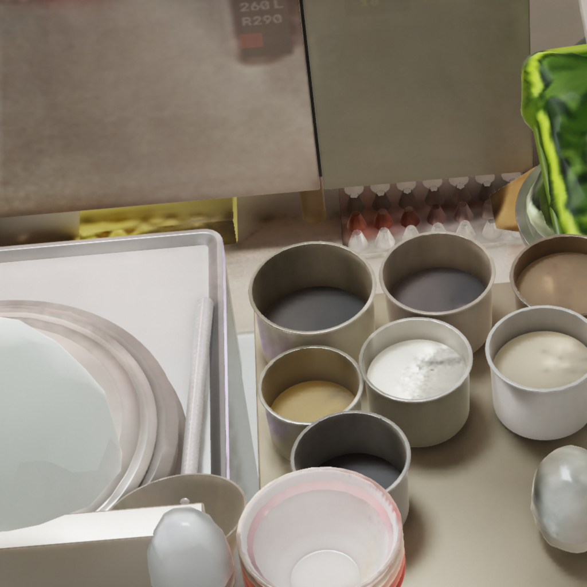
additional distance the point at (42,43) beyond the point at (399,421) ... 105 centimeters
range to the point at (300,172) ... 388 centimeters
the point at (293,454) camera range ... 253 centimeters
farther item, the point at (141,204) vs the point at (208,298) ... the point at (141,204)
